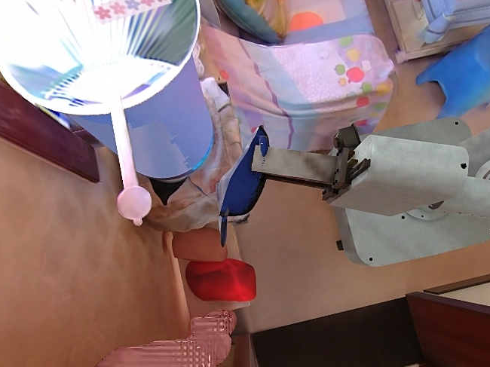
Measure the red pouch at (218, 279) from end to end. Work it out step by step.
Actual span ~ 21.6 cm
Edge pixels: (186, 279), (256, 279)
Apparent span = 256 - 186 = 70 px
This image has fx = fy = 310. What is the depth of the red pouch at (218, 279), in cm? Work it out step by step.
Distance = focal length * actual span / apparent span = 310 * 21.6 / 70 = 95.7 cm
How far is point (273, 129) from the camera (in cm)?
106.6
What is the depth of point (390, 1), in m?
1.541
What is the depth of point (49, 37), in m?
0.399
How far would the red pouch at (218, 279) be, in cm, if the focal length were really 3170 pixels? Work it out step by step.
Distance = focal length * actual span / apparent span = 3170 * 21.6 / 70 = 978.2 cm
